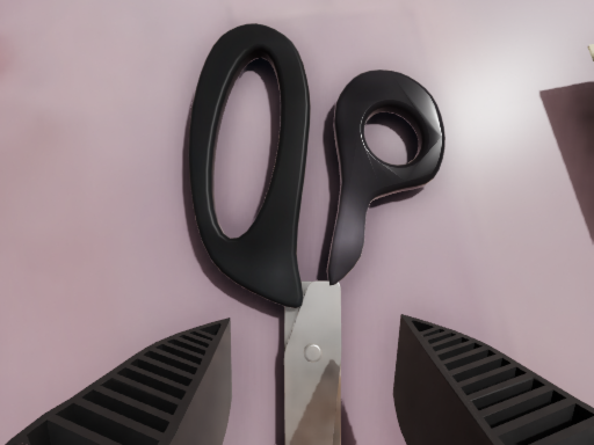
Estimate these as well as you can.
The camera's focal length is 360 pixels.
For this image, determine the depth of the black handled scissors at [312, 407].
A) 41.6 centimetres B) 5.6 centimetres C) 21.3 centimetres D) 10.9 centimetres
D
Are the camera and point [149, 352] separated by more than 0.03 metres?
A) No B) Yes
B
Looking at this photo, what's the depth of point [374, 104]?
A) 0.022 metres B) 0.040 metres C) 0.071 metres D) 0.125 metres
D
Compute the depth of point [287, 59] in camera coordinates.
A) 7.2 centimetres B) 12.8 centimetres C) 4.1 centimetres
B
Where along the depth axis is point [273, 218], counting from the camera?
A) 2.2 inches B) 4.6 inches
B
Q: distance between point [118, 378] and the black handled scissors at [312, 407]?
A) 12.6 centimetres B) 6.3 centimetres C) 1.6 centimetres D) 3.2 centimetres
B
